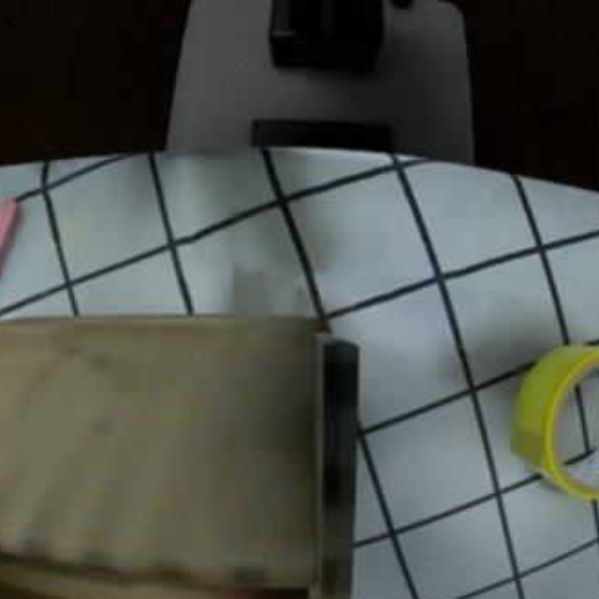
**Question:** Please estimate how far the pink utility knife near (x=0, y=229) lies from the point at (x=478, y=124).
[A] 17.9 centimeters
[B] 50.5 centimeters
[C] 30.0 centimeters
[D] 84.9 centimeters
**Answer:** [D]

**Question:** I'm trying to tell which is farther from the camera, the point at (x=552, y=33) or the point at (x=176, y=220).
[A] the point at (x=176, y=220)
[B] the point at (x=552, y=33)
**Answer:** [B]

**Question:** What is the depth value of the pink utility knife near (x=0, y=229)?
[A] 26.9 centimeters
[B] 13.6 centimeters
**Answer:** [A]

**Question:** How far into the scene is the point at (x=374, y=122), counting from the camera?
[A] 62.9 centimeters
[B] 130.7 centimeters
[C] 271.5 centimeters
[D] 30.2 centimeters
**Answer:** [A]

